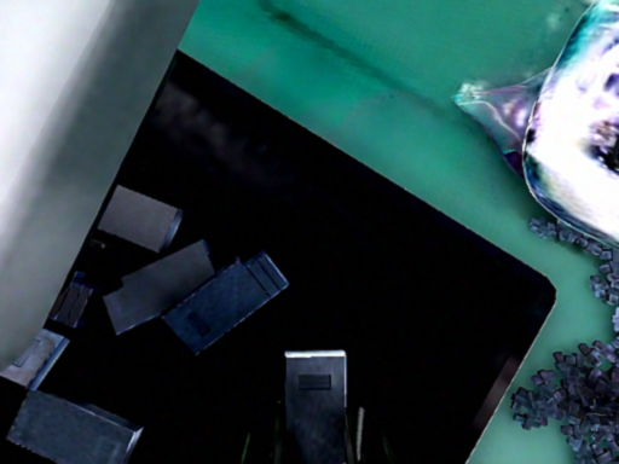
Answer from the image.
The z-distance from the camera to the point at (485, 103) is 155 millimetres.
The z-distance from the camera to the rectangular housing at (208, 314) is 135 millimetres.
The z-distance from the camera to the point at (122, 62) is 27 millimetres.
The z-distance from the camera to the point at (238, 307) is 138 millimetres.
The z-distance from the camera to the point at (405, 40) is 170 millimetres.
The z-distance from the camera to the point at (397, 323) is 142 millimetres.
